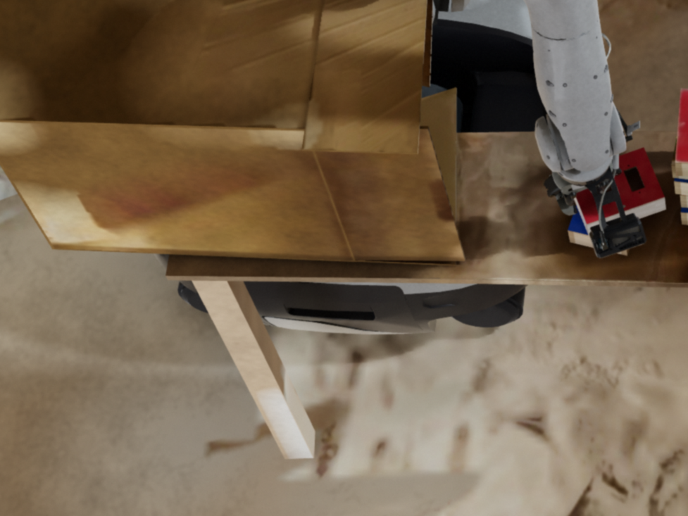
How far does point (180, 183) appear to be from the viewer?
10.541ft

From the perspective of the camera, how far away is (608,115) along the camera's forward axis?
2.95m

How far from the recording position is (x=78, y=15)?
3.16 m

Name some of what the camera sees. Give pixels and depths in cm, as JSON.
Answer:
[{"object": "cardboard box", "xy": [108, 123], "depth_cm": 308.2}]

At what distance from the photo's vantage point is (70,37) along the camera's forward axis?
314.9 centimetres

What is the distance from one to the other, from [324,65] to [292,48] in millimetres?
54

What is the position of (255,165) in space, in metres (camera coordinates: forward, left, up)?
(3.136, 0.115, 0.121)

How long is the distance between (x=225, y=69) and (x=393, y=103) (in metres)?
0.23

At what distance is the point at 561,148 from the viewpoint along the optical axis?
3.00 m

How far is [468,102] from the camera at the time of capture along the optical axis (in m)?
4.19

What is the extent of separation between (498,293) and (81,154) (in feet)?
3.28

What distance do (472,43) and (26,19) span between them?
3.474ft

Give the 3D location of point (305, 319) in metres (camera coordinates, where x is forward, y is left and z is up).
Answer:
(4.027, 0.064, -0.102)

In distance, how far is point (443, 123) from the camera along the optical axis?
3435 millimetres

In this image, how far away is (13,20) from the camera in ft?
10.42

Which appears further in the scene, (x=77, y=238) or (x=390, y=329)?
(x=390, y=329)

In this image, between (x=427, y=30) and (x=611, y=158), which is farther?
(x=427, y=30)

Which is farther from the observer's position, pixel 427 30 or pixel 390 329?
pixel 390 329
